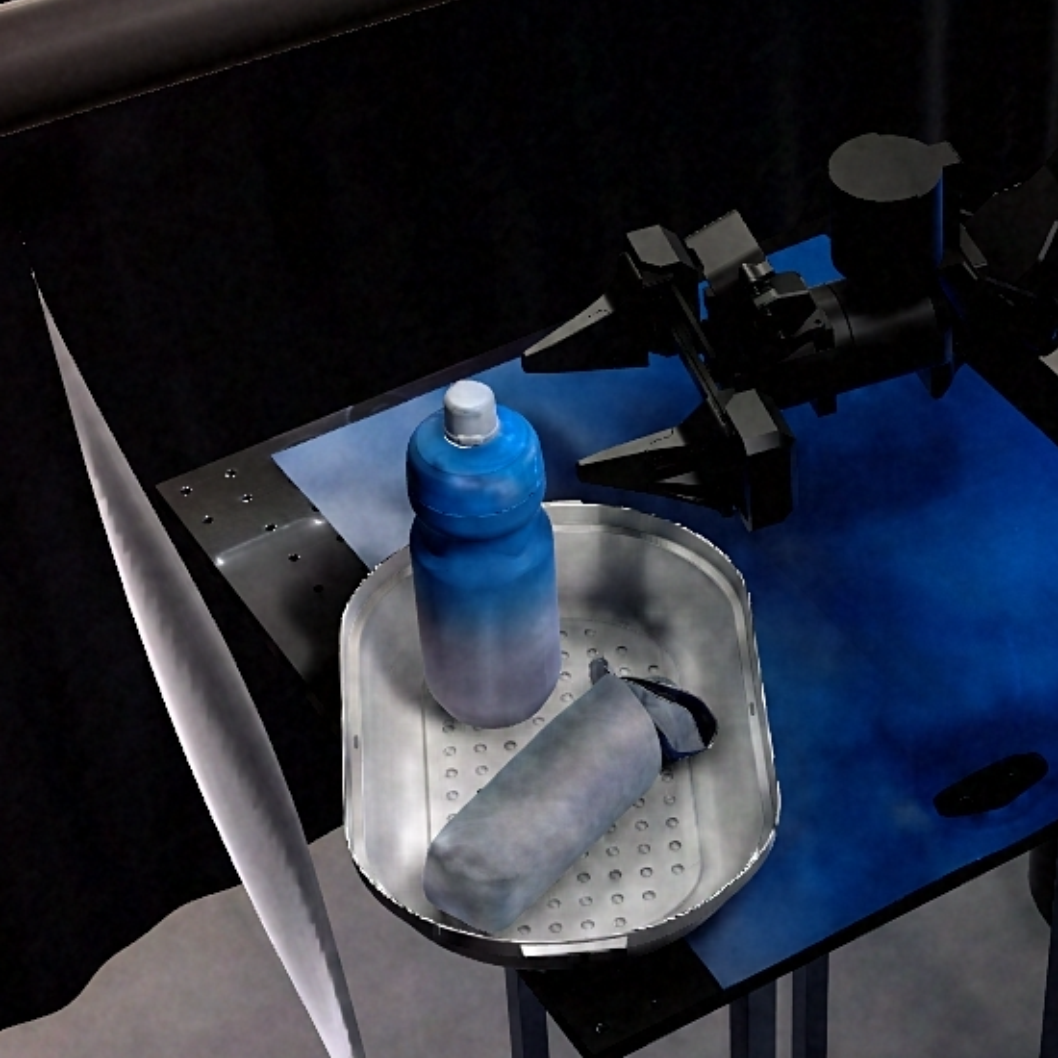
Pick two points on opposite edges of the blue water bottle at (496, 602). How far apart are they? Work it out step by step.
True size ≈ 7.3 cm
Endpoints: (417, 611), (557, 596)
Size in pixels = √((557 − 417)² + (611 − 596)²) = 141 px
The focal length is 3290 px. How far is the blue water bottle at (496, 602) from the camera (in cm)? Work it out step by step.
Distance from the camera = focal length × true size ÷ size in pixels = 3290 × 7.3 ÷ 141 = 170.3 cm
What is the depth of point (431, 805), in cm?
171.8
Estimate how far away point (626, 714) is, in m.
1.701
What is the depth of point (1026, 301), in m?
1.674
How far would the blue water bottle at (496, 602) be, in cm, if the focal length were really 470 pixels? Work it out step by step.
Distance from the camera = focal length × true size ÷ size in pixels = 470 × 7.3 ÷ 141 = 24.3 cm
